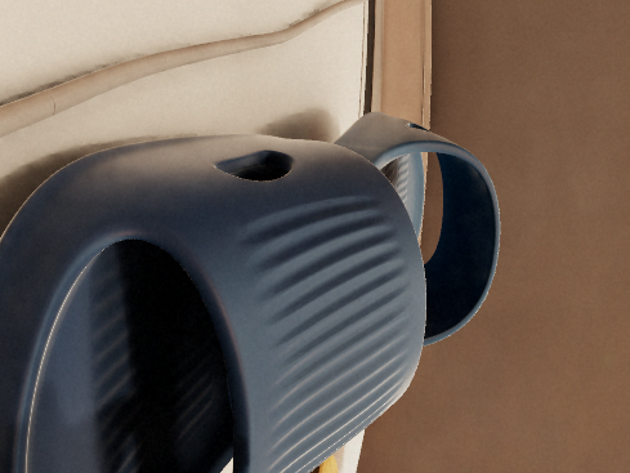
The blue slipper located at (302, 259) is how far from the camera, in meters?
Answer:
0.134 m
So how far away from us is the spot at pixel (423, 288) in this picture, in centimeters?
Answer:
17.6 cm
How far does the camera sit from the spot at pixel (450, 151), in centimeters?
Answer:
23.6 cm
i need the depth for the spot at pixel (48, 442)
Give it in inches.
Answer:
3.5 in
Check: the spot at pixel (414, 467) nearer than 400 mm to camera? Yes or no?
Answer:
no
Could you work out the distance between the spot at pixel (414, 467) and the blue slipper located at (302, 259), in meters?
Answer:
0.526 m
